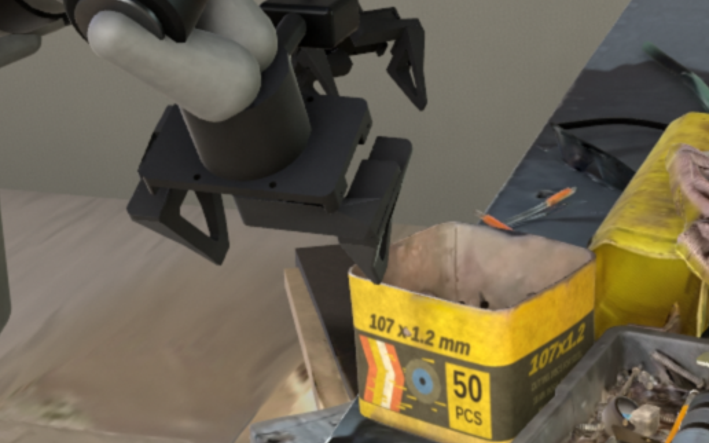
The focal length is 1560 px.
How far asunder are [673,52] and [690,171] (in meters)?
0.844

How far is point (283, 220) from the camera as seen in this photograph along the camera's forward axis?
759 mm

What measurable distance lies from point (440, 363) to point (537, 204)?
0.482 meters

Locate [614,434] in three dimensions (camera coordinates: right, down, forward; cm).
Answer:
(16.6, 13.5, 98.8)

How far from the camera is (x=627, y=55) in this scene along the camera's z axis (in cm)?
198.2

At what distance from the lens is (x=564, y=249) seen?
1.095 meters

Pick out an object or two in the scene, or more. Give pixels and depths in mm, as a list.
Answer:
- green hose (651, 51): 1952 mm

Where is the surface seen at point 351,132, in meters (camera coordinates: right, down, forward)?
(-0.002, -0.043, 0.757)

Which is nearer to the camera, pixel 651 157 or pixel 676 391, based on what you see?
pixel 676 391

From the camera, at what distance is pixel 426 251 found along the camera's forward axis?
1.135 meters

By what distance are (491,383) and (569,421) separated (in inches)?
2.50

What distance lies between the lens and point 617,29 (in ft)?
6.935

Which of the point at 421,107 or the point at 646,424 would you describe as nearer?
the point at 646,424

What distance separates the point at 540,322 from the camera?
1.017 m

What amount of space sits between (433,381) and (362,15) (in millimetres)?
584

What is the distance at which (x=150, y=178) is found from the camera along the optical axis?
76.5 cm

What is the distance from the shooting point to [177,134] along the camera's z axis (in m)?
0.781

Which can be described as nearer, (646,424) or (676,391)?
(646,424)
